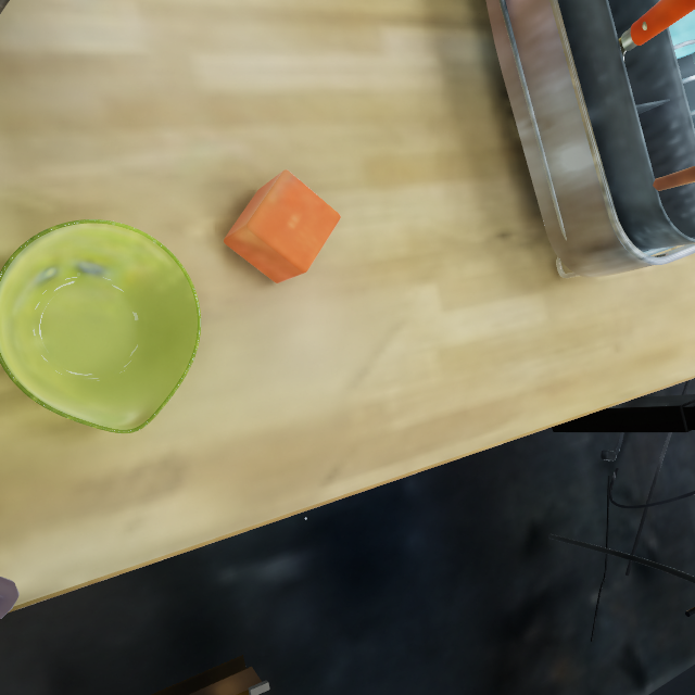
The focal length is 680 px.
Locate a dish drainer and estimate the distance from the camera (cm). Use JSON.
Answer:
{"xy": [563, 179], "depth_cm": 52.2}

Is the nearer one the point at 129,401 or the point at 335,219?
the point at 129,401

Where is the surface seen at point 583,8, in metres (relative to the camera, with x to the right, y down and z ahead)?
(0.164, -0.236, 0.474)

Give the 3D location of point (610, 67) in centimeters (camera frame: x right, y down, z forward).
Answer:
(18.1, -19.3, 46.9)

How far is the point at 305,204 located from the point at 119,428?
18.8 centimetres

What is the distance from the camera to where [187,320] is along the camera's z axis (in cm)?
42.1

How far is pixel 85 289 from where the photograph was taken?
0.436 metres

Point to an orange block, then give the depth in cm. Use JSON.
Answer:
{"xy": [262, 232], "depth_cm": 44.1}

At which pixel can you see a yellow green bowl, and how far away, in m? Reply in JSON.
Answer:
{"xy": [64, 302], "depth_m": 0.429}

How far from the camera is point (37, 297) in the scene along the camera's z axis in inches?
16.51

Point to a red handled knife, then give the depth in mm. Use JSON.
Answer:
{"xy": [662, 14], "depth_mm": 397}

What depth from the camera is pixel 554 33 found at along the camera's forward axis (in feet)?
1.612

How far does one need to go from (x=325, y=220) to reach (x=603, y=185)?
0.679 ft

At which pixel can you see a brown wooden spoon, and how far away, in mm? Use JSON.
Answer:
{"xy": [658, 185], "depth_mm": 463}

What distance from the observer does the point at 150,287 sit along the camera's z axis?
44.0 cm

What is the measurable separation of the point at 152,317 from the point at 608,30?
362 millimetres

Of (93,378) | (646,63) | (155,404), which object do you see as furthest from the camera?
(646,63)

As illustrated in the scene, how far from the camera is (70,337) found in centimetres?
42.9

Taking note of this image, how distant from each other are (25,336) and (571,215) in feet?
1.301

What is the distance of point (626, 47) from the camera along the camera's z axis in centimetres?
44.9

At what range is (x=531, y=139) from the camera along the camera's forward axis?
53.6 centimetres

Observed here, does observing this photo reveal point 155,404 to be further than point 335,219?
No
